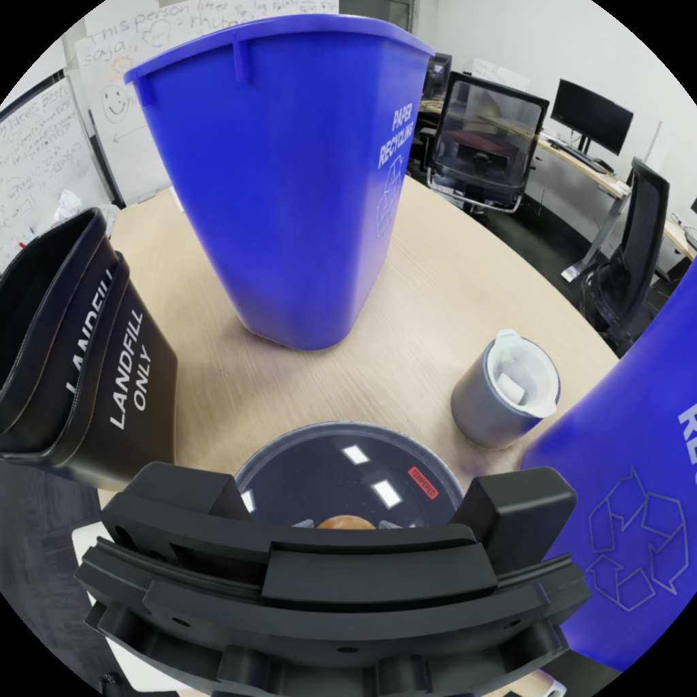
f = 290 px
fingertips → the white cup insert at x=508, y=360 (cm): 21.8
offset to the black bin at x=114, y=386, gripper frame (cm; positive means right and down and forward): -16.7, -5.8, 4.3
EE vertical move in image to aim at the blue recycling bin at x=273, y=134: up
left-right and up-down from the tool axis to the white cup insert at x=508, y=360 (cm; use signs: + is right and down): 16.0, -4.8
